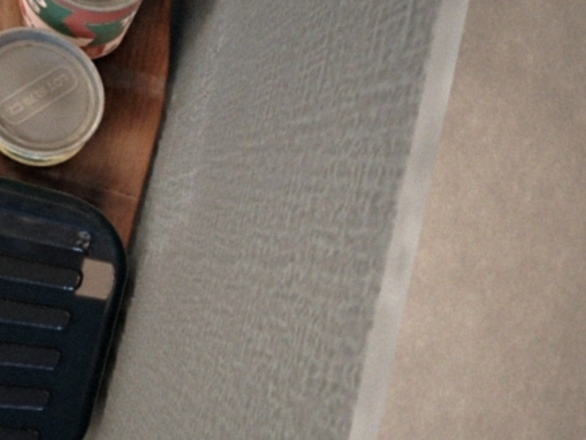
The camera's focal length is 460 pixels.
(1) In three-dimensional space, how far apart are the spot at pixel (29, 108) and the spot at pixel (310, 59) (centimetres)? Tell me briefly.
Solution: Straight line: 16.7 centimetres.
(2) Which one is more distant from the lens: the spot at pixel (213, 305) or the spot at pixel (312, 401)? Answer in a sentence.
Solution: The spot at pixel (213, 305) sits farther back.
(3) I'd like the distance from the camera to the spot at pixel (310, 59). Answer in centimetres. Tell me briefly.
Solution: 16.1 centimetres or so.
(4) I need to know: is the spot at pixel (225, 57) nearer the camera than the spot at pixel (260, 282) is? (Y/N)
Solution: N.
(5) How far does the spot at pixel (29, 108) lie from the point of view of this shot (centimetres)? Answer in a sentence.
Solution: It's about 23.8 centimetres away.
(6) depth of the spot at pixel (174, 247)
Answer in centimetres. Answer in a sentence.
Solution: It's about 23.9 centimetres away.
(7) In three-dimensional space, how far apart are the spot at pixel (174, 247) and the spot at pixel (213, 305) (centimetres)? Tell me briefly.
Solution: Looks like 7.3 centimetres.
